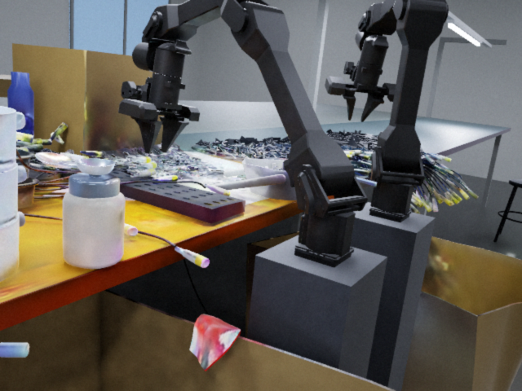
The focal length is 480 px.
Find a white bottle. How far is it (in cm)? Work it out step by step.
Location: (83, 236)
Edges: (94, 198), (94, 268)
Size in the image = 268 - 198 = 70 px
Physical size ≈ 8.2 cm
Distance from the camera = focal length * physical size / size in the image = 480 * 8.2 / 70 = 56.2 cm
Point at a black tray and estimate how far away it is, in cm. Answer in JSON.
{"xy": [195, 208], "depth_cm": 76.7}
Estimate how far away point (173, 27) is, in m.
0.866
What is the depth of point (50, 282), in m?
0.511
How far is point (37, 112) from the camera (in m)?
1.100
